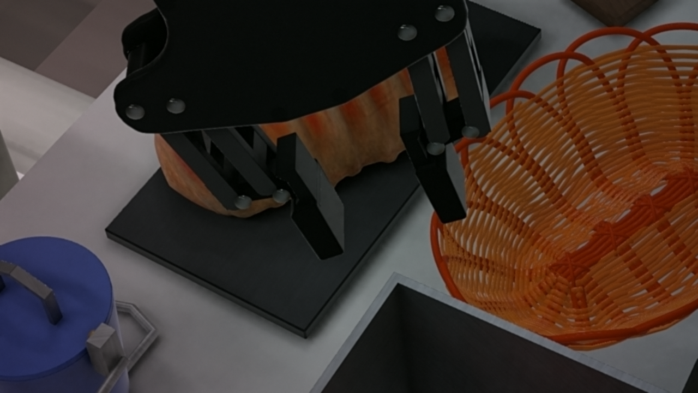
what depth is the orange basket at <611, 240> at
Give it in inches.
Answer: 29.3
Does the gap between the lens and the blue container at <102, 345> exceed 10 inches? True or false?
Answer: true
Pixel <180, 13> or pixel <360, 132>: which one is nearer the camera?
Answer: pixel <180, 13>
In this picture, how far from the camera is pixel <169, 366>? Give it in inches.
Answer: 29.4
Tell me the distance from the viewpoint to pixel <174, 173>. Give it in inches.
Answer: 30.2
